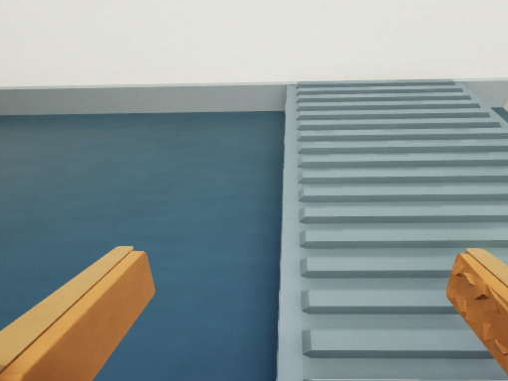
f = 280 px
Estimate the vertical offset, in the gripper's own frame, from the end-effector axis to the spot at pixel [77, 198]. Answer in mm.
47 mm down.
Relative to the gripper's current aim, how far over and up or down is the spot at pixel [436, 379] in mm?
61 mm right, 71 mm down.
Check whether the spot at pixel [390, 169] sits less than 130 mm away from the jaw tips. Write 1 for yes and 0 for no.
0
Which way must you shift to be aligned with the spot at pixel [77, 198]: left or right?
Left.
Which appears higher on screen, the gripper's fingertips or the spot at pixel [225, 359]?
The gripper's fingertips.
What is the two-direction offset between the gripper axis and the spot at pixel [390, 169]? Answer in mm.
79 mm right, 13 mm down.
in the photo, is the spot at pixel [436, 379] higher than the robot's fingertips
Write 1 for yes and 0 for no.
0.
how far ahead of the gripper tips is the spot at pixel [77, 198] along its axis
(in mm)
Around 197 mm.
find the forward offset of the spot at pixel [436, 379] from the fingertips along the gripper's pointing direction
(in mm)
Around 27 mm.
